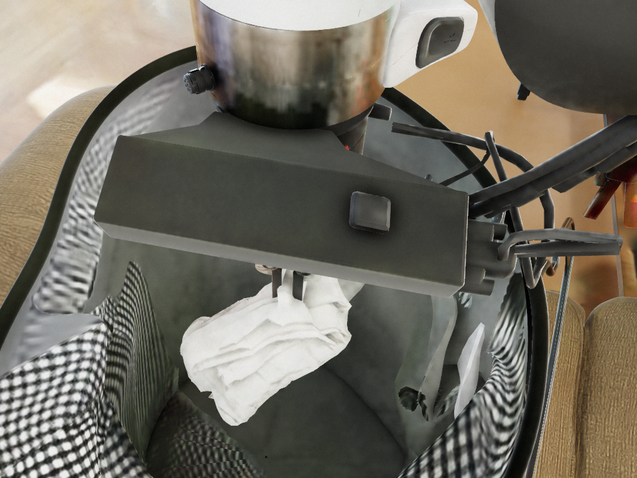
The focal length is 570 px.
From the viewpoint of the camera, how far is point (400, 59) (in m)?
0.247

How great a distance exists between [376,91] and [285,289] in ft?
0.585

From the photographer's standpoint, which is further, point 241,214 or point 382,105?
point 382,105

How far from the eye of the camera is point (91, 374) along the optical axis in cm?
32.4

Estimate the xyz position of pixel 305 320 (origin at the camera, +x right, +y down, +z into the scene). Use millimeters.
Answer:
(-9, 56, 392)

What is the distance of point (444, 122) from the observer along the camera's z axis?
5.936 feet

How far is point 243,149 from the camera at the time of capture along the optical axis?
0.740 feet

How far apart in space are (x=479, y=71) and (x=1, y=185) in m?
1.716

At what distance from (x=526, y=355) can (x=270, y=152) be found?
6.91 inches

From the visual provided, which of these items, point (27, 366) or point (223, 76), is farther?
point (27, 366)

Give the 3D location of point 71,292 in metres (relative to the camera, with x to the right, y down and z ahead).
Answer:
(-0.155, 0.034, 0.359)

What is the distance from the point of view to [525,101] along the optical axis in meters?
1.872

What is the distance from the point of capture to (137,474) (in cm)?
34.5

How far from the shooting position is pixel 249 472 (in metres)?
0.653

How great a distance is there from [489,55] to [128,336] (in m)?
1.897

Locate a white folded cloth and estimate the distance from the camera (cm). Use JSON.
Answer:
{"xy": [228, 358], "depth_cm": 40.6}

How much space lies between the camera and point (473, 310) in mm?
358
